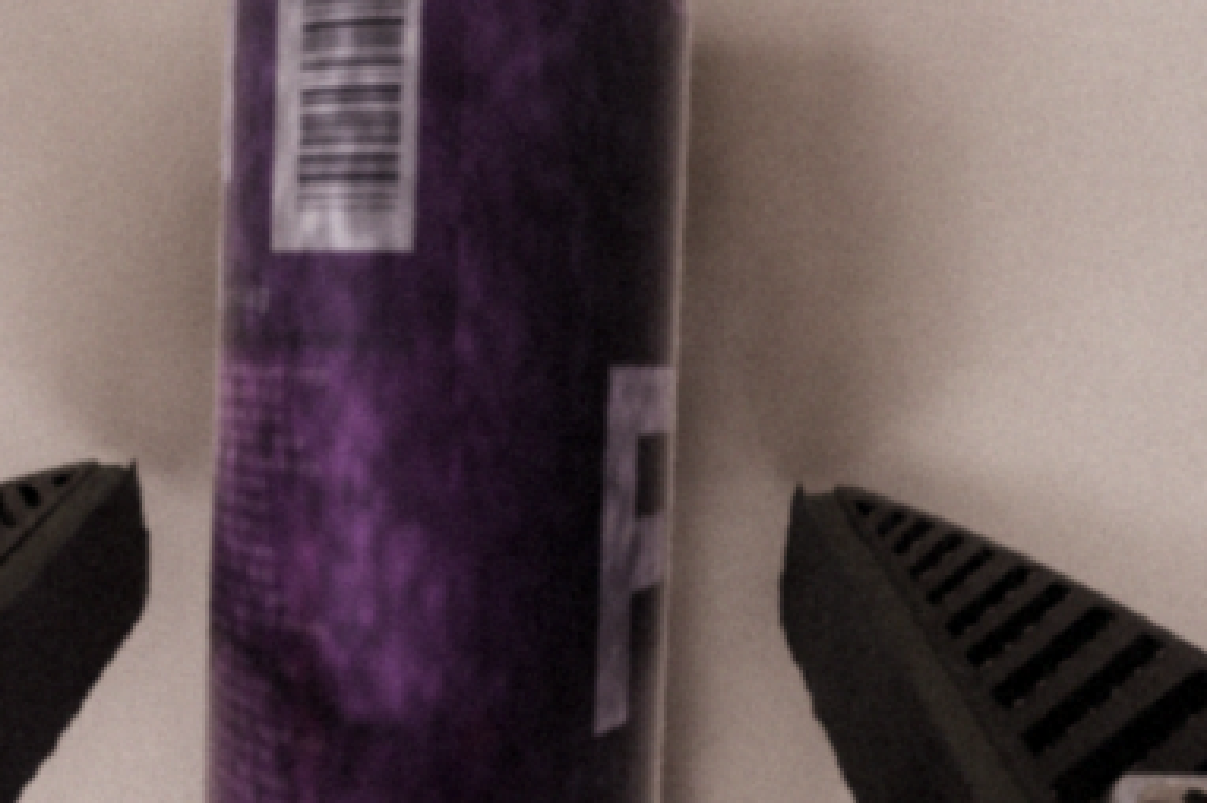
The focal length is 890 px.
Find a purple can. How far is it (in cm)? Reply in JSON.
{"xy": [494, 292], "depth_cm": 8.7}
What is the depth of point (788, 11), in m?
0.143
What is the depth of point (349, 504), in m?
0.087
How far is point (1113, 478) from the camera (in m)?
0.146
